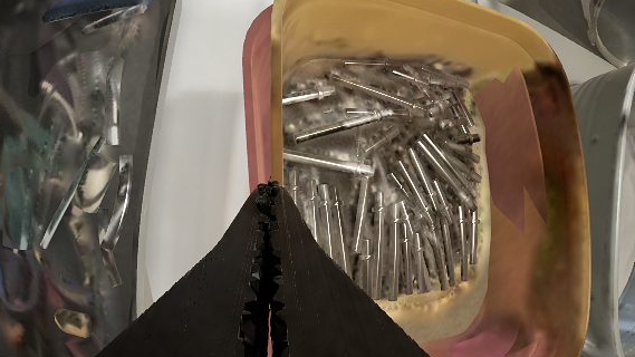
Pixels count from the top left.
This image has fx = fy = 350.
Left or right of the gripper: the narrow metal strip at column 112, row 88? left
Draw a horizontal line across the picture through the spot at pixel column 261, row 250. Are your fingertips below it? no
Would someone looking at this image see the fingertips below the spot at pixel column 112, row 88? yes
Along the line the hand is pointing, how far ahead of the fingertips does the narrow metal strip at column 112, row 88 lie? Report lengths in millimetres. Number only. 139
